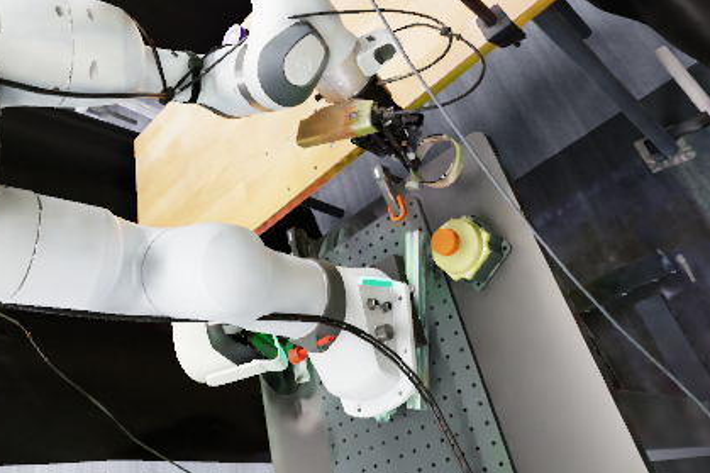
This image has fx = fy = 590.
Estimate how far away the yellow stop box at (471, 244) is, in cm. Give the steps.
Actual size ≈ 9.2 cm
Opposite edges: (448, 274), (487, 225)
Apparent size = √((487 - 448)² + (274 - 225)²) = 63 px
Depth = focal length × actual size / apparent size = 590 × 9.2 / 63 = 86.2 cm
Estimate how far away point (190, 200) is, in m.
1.482
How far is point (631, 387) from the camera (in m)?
1.452
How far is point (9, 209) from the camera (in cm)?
54.5
